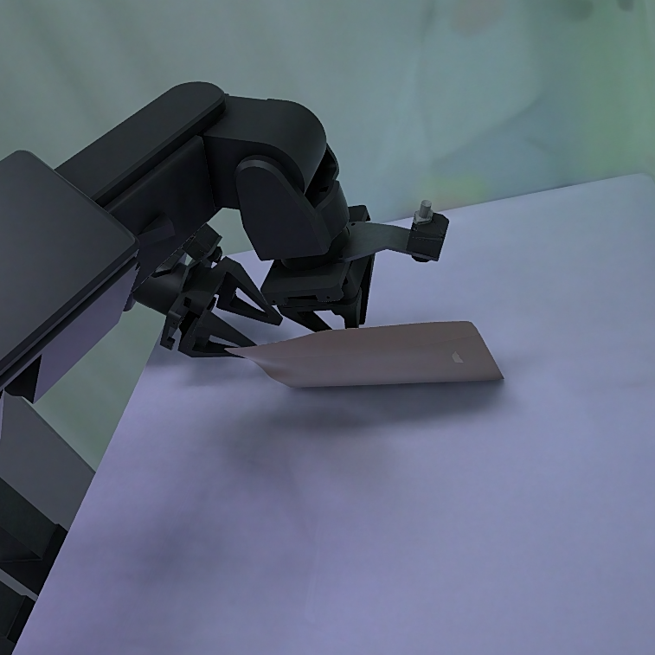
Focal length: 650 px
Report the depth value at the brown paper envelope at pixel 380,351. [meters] approx. 0.527 m
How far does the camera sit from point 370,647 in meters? approx. 0.455 m
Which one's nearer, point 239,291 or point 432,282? point 432,282
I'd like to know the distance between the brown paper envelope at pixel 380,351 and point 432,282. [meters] approx. 0.214 m
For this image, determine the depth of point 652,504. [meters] approx. 0.461 m
